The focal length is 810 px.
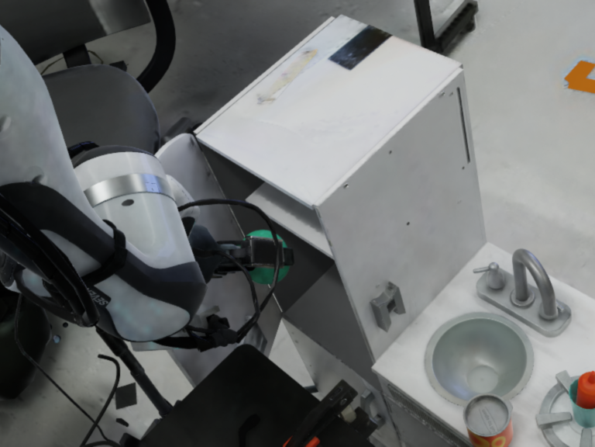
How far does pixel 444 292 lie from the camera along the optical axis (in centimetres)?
132.9

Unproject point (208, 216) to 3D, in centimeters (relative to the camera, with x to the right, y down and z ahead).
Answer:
(-13.1, -1.1, 120.3)

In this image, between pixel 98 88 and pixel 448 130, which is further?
pixel 98 88

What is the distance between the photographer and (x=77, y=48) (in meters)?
2.05

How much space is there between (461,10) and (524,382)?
151.3cm

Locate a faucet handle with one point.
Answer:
(498, 280)

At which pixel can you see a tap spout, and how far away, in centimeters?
(548,299), 112.2 centimeters

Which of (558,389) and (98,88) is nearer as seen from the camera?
(558,389)

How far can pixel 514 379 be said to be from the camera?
1243 mm

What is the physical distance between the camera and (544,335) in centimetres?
122.8

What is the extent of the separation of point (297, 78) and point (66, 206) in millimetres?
658

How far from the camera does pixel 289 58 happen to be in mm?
1206

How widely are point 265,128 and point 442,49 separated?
1376 millimetres

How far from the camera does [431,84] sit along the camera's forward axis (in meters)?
1.09

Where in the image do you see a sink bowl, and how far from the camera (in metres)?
[456,350], 1.298 metres

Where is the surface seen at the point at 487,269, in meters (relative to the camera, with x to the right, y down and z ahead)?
(0.299, 0.072, 1.259)

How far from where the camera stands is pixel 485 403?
113.6 cm

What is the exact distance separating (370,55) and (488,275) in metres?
0.40

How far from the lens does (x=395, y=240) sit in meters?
1.16

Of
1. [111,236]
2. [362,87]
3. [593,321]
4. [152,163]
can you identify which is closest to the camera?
[111,236]
